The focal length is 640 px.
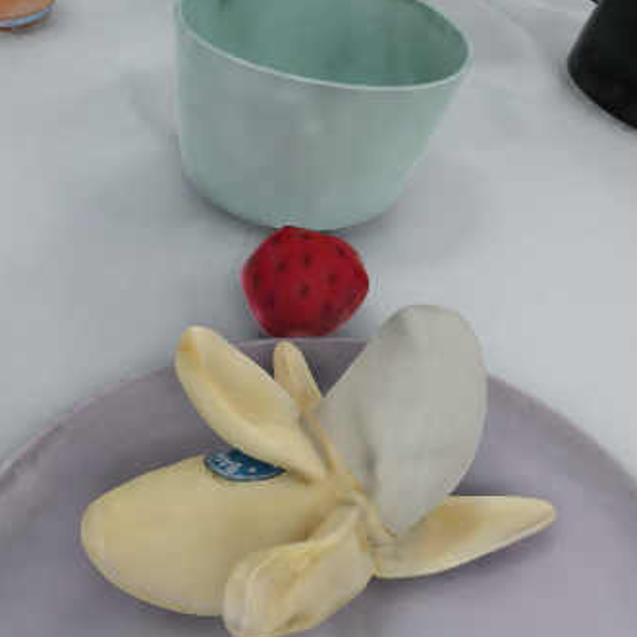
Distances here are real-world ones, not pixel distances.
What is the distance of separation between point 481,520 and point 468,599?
0.085ft

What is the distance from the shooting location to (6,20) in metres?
0.357

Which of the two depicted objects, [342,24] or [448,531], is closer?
[448,531]

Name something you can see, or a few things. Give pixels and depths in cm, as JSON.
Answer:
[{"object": "green cup", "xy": [327, 149], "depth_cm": 23.7}, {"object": "banana", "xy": [367, 450], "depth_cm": 15.2}]

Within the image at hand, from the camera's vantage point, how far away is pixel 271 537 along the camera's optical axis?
0.145 metres

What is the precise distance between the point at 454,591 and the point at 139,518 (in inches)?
4.01

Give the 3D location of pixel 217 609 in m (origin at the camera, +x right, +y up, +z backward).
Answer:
(-0.027, -0.072, -0.148)

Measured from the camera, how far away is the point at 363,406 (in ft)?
0.507

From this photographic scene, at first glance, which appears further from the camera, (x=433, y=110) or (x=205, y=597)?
(x=433, y=110)

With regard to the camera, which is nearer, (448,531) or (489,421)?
(448,531)

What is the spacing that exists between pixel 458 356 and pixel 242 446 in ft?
0.190

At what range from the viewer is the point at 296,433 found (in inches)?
6.26

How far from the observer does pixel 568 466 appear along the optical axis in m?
0.218

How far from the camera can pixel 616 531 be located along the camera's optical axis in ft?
0.673

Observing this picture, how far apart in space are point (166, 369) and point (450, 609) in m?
0.120

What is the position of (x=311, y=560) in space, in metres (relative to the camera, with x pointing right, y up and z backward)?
(-0.002, -0.048, -0.121)

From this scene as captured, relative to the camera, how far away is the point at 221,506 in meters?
0.149

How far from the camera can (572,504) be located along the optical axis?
0.210 m
